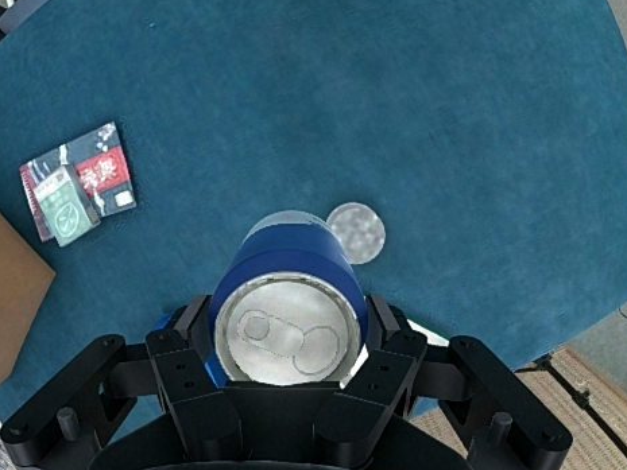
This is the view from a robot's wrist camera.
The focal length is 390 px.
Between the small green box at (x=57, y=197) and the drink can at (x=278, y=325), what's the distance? approx. 356 mm
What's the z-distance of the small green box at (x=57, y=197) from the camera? approx. 361 mm
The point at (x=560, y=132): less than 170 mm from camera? no
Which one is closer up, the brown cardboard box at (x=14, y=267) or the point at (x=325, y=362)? the point at (x=325, y=362)
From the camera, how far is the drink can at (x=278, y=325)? approx. 138 mm
